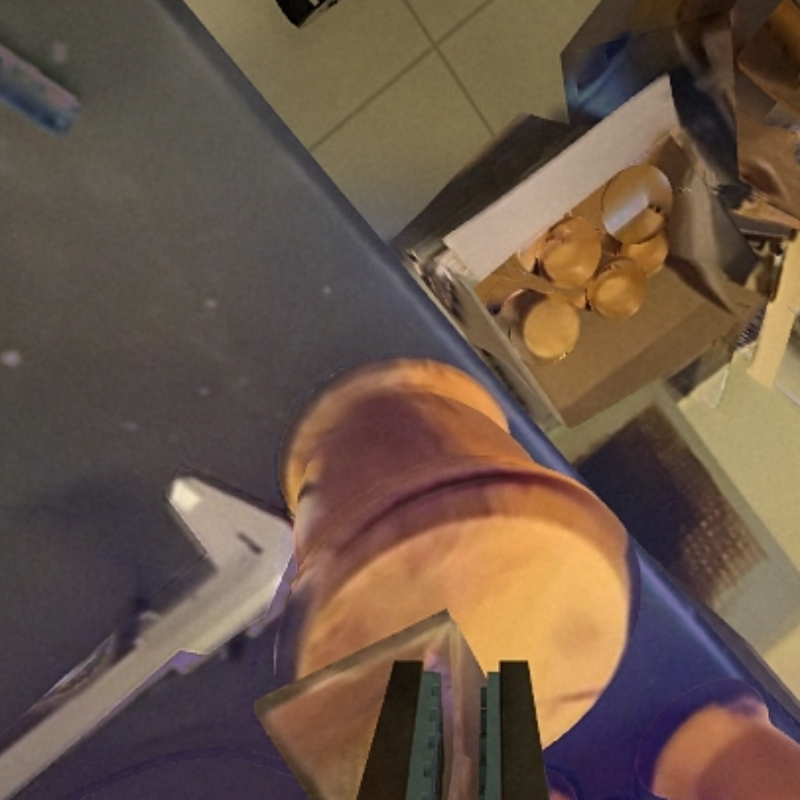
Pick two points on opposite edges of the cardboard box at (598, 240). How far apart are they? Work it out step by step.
True size ≈ 38.9 cm
Opposite edges: (468, 338), (695, 168)
Size in the image = √((695 - 468)² + (338 - 168)²) = 284 px
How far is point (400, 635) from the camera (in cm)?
11.2
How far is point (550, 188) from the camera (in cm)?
67.4
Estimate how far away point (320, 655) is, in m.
0.143
